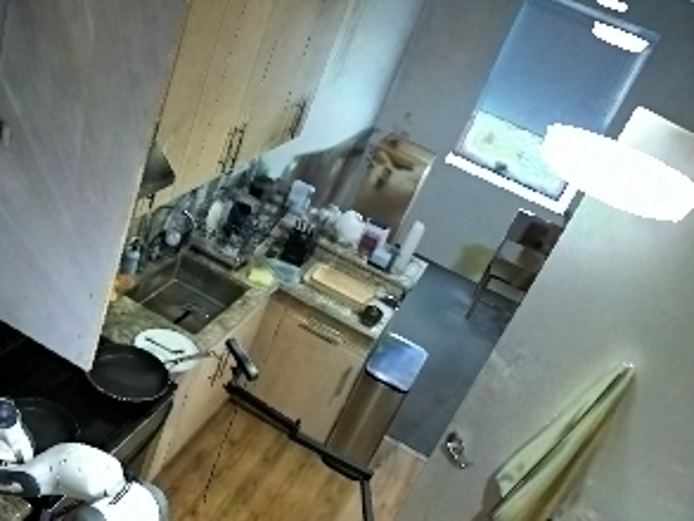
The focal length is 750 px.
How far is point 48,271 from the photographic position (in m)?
1.768

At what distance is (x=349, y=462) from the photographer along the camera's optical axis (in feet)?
7.192

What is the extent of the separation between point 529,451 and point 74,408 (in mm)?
1618

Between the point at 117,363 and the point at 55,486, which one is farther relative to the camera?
the point at 117,363

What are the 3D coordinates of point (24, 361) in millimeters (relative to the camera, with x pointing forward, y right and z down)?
(2551, -1147, 358)

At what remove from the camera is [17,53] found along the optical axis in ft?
5.245

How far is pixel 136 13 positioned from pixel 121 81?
0.142 m

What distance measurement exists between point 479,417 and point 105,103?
1.997 metres

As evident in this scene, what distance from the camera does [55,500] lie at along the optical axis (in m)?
2.120

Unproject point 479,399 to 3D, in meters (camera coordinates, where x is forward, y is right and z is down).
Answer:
(2.997, 0.511, 0.543)

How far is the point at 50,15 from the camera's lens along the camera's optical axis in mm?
1544

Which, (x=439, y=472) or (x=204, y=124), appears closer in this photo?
(x=204, y=124)

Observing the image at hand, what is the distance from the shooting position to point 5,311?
1.856 meters

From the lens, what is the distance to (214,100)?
2.802 m

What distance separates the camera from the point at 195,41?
2440mm

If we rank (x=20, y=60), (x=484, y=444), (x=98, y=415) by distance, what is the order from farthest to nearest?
(x=484, y=444) > (x=98, y=415) > (x=20, y=60)

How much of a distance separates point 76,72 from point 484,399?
202.3 cm
